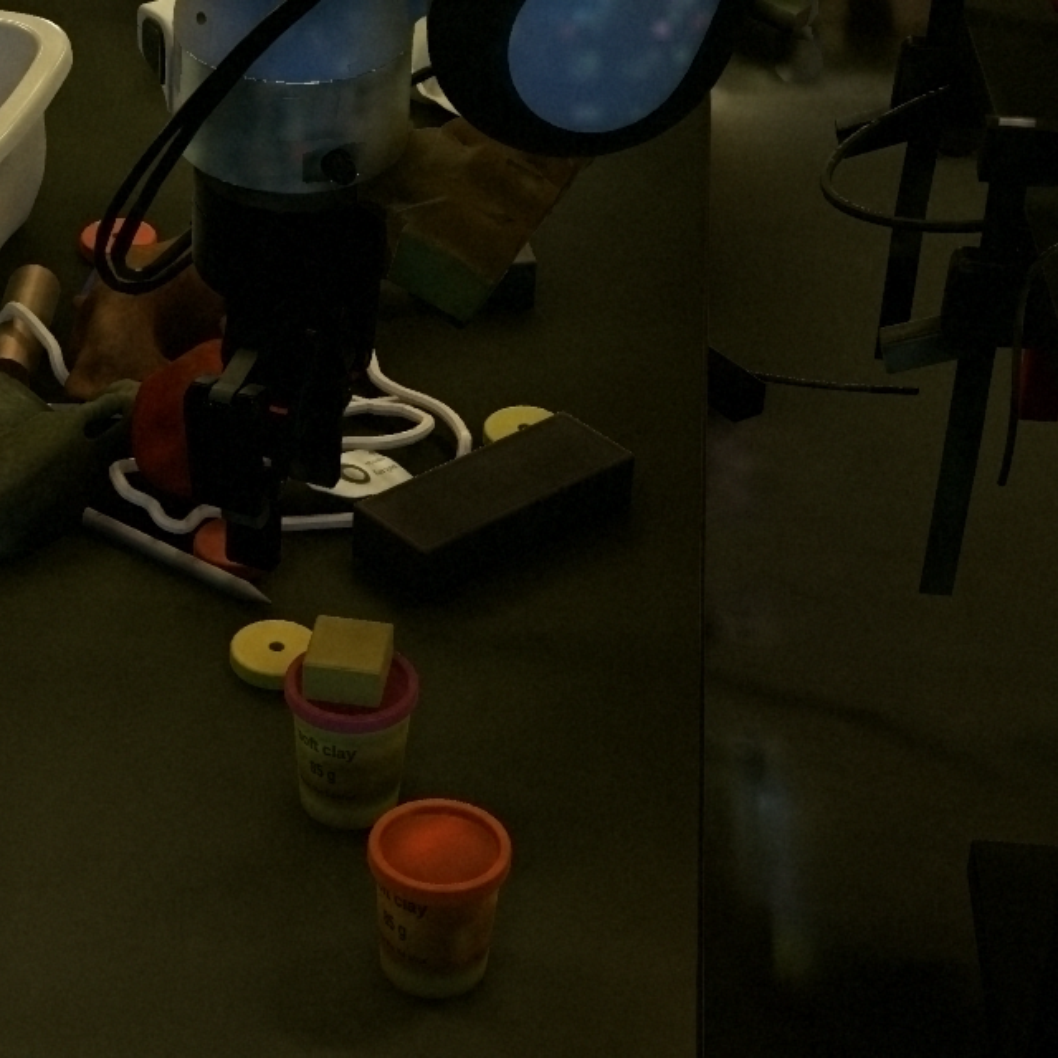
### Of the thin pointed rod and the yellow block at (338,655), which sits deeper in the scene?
The thin pointed rod.

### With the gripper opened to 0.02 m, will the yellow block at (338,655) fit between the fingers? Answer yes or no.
No.

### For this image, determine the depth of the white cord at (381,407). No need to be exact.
1.4 m.

